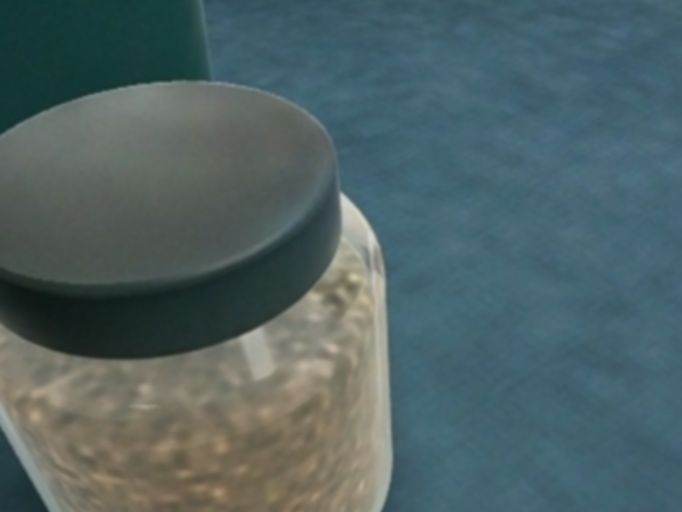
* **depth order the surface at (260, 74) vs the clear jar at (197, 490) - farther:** surface at (260, 74)
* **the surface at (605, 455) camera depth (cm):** 18.8
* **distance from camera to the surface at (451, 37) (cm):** 38.3
